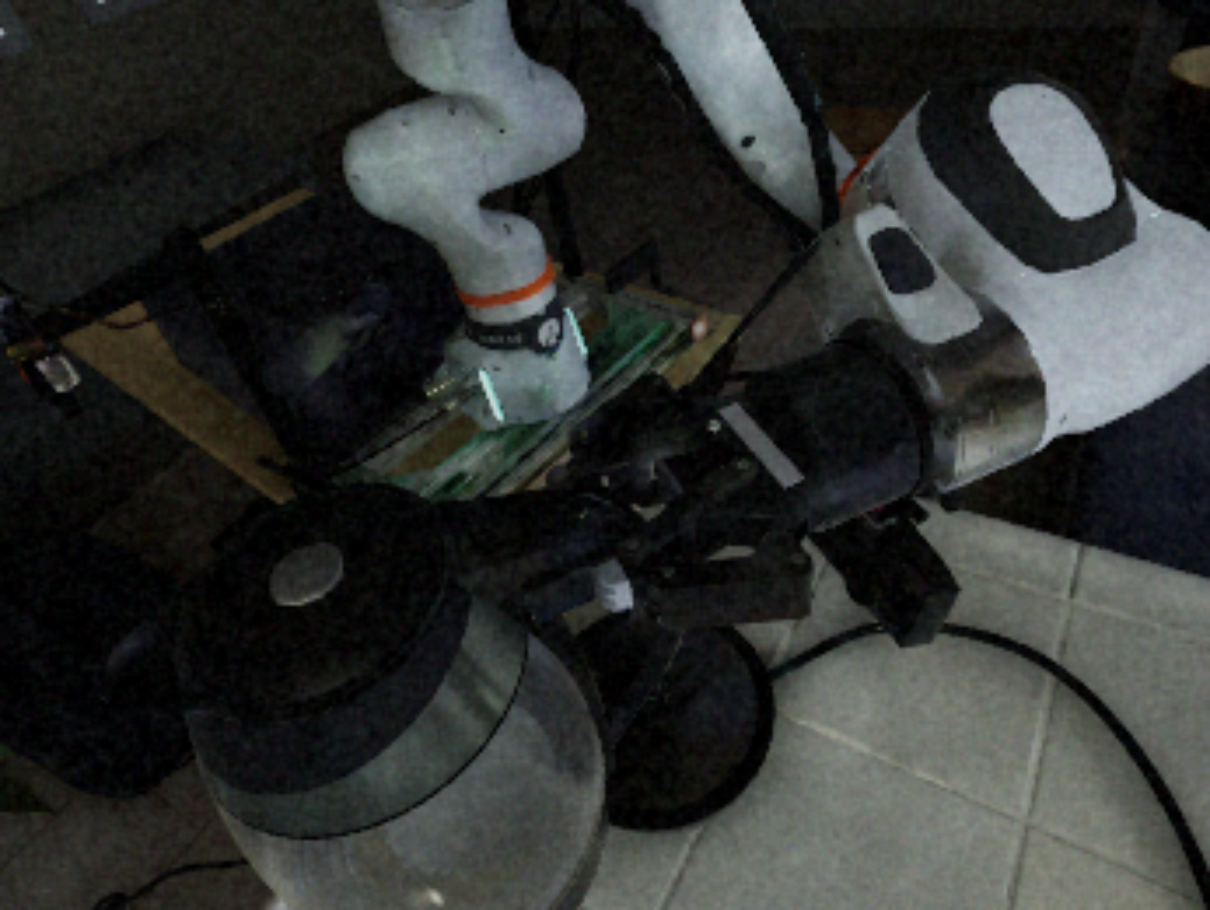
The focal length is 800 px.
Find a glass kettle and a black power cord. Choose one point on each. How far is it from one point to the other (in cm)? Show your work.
Glass kettle: pixel (382, 733), depth ≈ 26.2 cm
Black power cord: pixel (1068, 680), depth ≈ 46.3 cm
Gap in the image plane ≈ 34.8 cm
Depth gap = 46.3 − 26.2 = 20.1 cm
Distance = √(gap in the image plane² + depth gap²) = √(34.8² + 20.1²) = 40.2 cm
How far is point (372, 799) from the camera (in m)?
0.268
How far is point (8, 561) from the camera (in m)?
1.442
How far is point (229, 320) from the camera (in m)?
0.865
